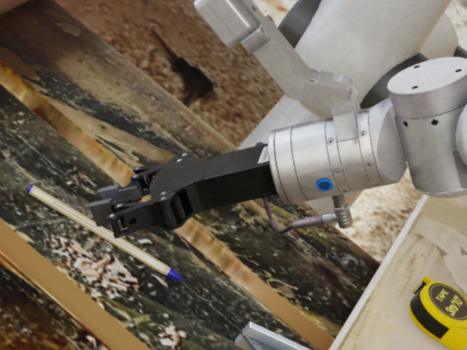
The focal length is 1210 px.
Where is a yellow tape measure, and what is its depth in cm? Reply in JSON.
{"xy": [449, 313], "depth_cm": 100.7}
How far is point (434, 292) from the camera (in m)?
1.021
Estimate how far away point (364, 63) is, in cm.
128.1
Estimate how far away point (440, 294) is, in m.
1.024
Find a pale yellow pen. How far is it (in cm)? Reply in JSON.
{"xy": [33, 190], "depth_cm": 97.1}
